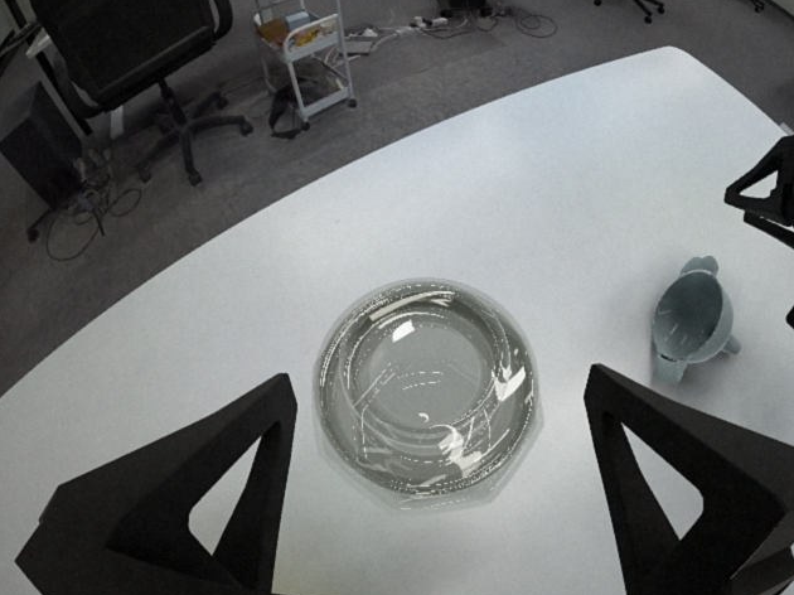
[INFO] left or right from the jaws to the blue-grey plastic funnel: right
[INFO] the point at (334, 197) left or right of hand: left
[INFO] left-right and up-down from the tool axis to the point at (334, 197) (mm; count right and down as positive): -98, 24
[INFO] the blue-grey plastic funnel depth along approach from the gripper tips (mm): 186
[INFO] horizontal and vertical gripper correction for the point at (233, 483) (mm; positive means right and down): -160, 179
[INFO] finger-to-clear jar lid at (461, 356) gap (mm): 24
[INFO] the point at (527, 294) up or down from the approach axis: down
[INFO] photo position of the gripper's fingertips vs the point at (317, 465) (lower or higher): higher
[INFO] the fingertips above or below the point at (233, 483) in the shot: above
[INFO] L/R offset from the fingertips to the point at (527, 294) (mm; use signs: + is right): 81
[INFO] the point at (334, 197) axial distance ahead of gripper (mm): 305
